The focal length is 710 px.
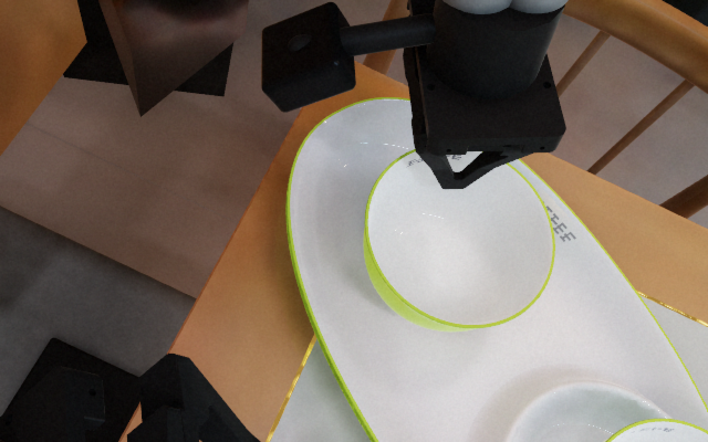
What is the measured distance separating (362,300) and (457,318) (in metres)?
0.060

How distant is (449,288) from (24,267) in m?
0.726

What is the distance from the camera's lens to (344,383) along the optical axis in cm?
39.9

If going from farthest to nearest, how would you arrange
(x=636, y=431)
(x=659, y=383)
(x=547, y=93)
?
(x=659, y=383) → (x=636, y=431) → (x=547, y=93)

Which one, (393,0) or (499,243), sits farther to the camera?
(393,0)

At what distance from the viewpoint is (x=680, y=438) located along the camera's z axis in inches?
15.73

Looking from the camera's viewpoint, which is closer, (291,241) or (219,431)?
(219,431)

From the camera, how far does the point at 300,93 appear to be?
34.0 centimetres

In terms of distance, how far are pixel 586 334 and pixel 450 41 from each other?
0.241 metres

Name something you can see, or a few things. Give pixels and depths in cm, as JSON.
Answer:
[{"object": "wooden chair", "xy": [645, 19], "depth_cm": 61.2}]

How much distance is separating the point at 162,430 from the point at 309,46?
193 millimetres

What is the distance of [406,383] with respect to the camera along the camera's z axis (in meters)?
0.434

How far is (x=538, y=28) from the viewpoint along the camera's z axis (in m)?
0.305

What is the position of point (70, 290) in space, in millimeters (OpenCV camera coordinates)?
(-386, 94, 973)

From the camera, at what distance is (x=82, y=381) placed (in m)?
0.218

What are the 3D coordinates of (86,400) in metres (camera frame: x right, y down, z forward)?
(-0.080, 0.054, 0.215)

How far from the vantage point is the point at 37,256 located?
38.62 inches

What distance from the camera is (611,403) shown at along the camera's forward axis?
44.0 centimetres
